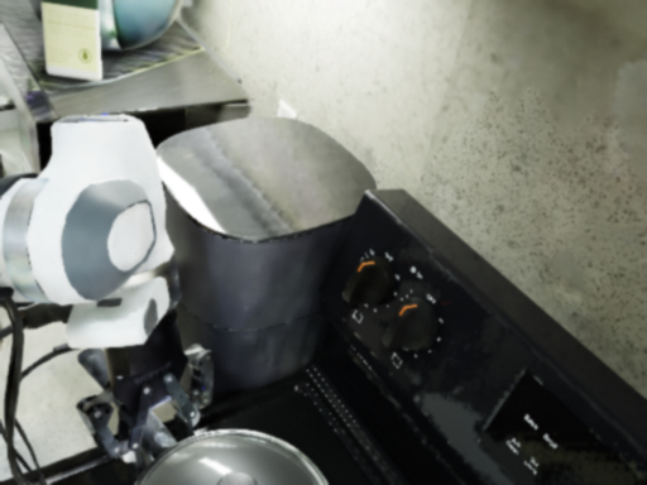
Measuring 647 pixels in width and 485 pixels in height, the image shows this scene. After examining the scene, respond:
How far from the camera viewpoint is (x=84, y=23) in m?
0.946

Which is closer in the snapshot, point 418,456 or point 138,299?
point 138,299

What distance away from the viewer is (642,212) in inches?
23.90

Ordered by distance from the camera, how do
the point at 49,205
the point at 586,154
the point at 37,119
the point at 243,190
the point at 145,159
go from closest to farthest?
the point at 49,205 < the point at 145,159 < the point at 586,154 < the point at 243,190 < the point at 37,119

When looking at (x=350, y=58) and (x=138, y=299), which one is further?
(x=350, y=58)

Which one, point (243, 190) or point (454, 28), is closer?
point (454, 28)

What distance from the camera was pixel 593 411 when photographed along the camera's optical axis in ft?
1.829

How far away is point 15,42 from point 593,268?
0.913m

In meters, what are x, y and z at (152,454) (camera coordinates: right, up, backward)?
(-0.171, -0.212, -0.680)

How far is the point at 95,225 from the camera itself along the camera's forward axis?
0.477 m

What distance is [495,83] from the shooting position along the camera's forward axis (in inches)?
28.22

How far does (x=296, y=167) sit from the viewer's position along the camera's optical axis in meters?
0.864

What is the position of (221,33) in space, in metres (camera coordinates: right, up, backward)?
(-0.183, 0.377, -1.225)

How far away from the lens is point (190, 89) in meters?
1.034

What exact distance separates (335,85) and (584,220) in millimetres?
433

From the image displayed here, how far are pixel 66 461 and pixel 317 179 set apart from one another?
43.3 centimetres

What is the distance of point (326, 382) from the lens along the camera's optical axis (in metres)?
0.890

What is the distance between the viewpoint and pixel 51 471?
734 millimetres

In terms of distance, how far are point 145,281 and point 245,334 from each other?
255 mm

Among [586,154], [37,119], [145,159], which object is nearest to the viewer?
[145,159]

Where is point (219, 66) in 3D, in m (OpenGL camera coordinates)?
(-0.172, 0.290, -1.120)

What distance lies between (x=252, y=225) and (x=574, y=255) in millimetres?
341

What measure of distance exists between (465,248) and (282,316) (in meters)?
0.244
